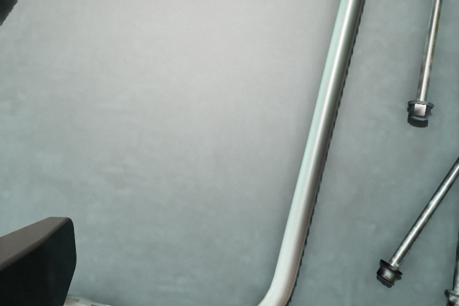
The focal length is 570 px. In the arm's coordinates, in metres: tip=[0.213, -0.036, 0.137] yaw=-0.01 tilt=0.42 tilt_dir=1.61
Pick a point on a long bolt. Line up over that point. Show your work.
Long bolt: pixel (386, 274)
Going straight down, the gripper lands at: (282, 218)
Error right in the image: about 0.041 m
Error up in the image: about -0.022 m
Image right, in the arm's axes = (cos(yaw), sin(yaw)) = (cos(-0.01), sin(-0.01)) = (1.000, -0.010)
Image up, in the arm's axes = (-sin(yaw), cos(yaw)) = (0.010, 1.000)
Move = error right * image right + error up * image up = 0.041 * (1.000, -0.010) + (-0.022) * (0.010, 1.000) = (0.041, -0.022) m
New position = tip + move = (0.213, -0.036) + (0.041, -0.022) = (0.254, -0.058) m
Distance to move = sqrt(0.041^2 + (-0.022)^2) = 0.047 m
Lined up already (within 0.02 m)? 0.047 >= 0.02, so no
